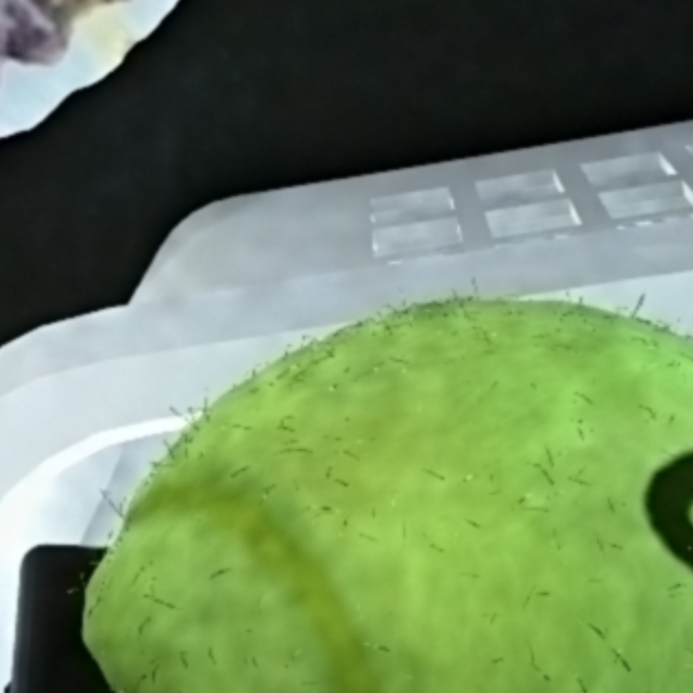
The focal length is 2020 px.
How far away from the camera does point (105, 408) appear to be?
0.672ft

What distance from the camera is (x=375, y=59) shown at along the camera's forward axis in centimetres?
30.9

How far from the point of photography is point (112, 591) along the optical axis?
0.140 metres

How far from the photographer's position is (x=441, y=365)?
137 millimetres

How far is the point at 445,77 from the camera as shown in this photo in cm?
31.0

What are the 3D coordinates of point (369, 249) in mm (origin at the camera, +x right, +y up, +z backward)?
(3, 13, -263)

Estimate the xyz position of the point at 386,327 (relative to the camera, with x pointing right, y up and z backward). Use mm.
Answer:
(3, 1, -144)

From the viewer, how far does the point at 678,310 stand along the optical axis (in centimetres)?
20.2

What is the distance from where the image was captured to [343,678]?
12.4 centimetres

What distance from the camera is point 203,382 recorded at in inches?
8.03

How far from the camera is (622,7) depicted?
30.7 cm

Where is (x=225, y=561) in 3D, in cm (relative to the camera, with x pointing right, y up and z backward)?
(-0.8, -1.4, -13.1)
